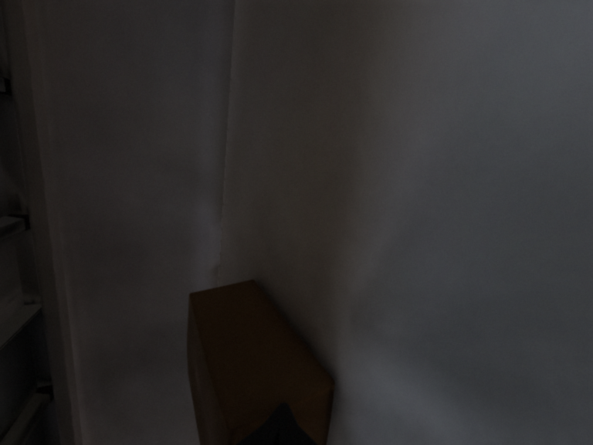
lens-to-point (x=215, y=351) distance (inches):
7.0
far object point (x=1, y=288) vs point (x=297, y=443):
point (x=1, y=288)
point (x=301, y=354) depth value (inches):
7.1
real distance point (x=215, y=351) to point (x=245, y=415) (inches):
2.3
point (x=243, y=350) distance from point (x=1, y=288) (inches):
16.3
nearest to cam (point (x=230, y=314)|point (x=243, y=350)):
point (x=243, y=350)
